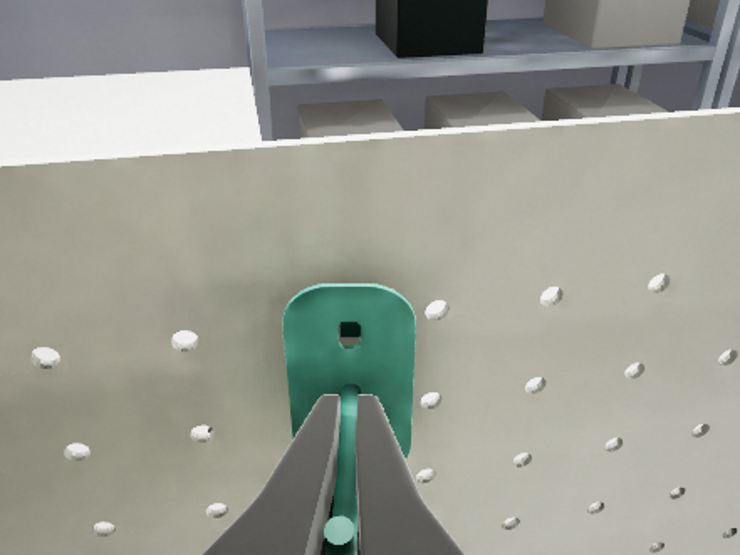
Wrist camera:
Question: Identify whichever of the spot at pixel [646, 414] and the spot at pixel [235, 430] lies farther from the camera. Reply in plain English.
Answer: Probably the spot at pixel [646, 414].

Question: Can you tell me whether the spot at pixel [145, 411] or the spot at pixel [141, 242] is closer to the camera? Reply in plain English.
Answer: The spot at pixel [141, 242] is nearer.

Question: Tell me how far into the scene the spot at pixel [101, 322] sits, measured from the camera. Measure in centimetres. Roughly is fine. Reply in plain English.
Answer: It's about 13 cm away.

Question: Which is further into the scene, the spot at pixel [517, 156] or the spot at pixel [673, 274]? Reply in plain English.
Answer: The spot at pixel [673, 274] lies farther out.

